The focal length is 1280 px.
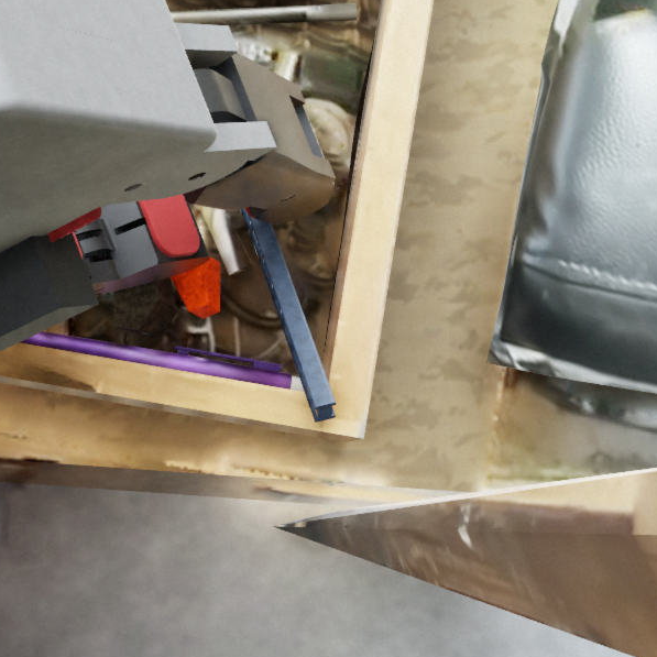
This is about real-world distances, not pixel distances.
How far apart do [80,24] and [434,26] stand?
1.188 ft

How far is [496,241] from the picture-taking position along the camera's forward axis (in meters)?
0.625

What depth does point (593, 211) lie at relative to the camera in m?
0.541

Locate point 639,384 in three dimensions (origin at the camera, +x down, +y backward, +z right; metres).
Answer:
(0.024, -0.556, 0.134)

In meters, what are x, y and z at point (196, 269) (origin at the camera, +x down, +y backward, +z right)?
(-0.027, -0.580, -0.060)

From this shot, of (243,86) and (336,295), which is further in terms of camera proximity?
(336,295)

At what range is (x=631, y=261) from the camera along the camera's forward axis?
536mm

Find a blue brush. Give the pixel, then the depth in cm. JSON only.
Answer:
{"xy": [319, 387], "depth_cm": 49.9}

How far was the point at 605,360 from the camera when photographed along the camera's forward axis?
1.804 ft

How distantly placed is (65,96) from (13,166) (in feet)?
0.094

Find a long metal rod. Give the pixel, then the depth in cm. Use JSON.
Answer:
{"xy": [259, 14], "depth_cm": 60.0}

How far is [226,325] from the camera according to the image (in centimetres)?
59.4

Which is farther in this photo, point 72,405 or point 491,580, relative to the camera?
point 72,405

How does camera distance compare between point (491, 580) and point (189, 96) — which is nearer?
point (189, 96)

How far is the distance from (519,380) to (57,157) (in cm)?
35.6

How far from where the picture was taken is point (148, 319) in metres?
0.571

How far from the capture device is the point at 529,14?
0.638 meters

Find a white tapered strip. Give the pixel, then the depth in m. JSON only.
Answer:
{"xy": [226, 244], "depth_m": 0.586}

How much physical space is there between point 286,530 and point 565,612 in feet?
0.748

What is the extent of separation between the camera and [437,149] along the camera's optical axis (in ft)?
2.062
